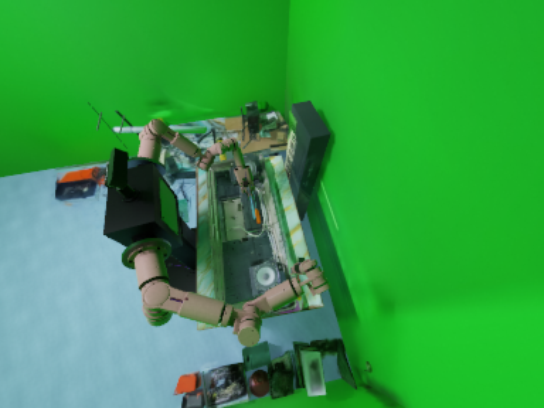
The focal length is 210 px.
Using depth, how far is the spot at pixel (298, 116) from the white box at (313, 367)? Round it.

About 1.4 m.

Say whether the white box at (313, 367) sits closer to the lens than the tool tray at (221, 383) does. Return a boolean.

true

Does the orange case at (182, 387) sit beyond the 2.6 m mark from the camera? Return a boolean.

false

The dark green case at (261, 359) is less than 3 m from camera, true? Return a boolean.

true

